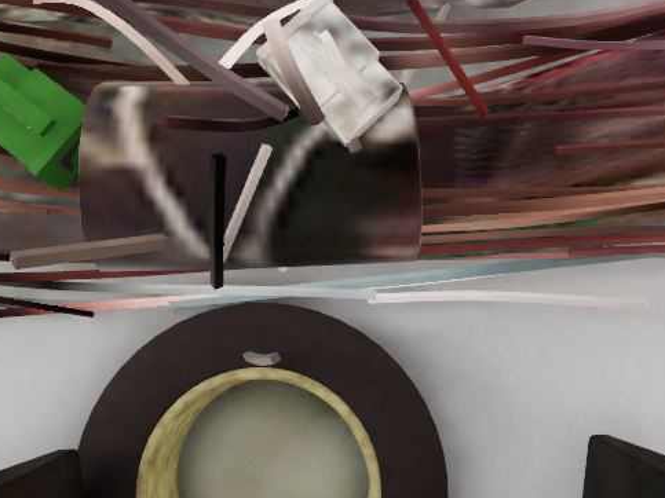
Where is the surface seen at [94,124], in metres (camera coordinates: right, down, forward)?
(-0.037, -0.019, 0.116)

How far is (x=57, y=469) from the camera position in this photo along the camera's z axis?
4.27 inches

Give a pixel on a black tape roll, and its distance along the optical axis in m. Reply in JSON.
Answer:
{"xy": [130, 446], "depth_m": 0.121}

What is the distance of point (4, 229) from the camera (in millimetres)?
138

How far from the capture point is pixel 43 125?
0.407 feet

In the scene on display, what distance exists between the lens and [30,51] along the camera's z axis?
0.140 m

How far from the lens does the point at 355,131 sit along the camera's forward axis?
103mm

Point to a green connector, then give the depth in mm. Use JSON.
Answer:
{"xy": [32, 102], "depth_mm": 127}

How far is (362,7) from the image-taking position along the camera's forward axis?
14.6cm

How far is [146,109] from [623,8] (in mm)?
89

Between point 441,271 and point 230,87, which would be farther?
point 441,271

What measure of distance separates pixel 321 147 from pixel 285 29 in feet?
0.063

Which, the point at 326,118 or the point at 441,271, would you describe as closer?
the point at 326,118

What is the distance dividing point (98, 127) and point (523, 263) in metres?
0.078

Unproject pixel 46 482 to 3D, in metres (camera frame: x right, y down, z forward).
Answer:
(-0.040, 0.033, 0.105)

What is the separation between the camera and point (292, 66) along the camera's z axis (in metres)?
0.093

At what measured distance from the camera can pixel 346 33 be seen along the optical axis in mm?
104

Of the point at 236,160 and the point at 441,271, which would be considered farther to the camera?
the point at 441,271

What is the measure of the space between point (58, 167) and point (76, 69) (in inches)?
0.81
